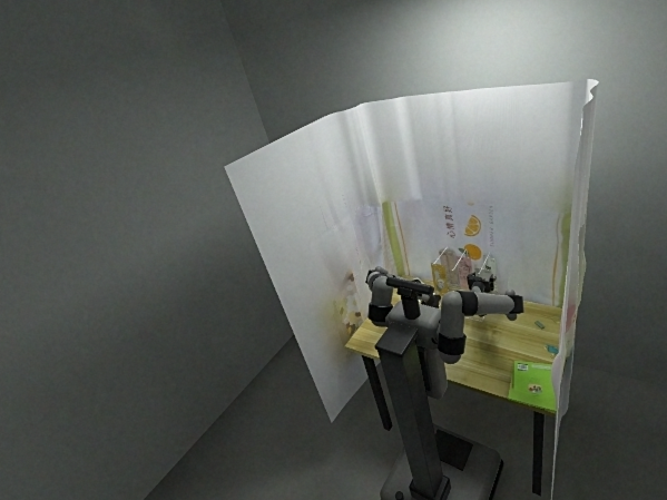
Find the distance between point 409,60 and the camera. 1.92 metres
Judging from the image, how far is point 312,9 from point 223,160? 1.06 metres
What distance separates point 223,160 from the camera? 2.58 metres
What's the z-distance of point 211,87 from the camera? 2.44 metres
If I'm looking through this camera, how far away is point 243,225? 2.78 metres
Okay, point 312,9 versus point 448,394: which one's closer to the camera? point 312,9
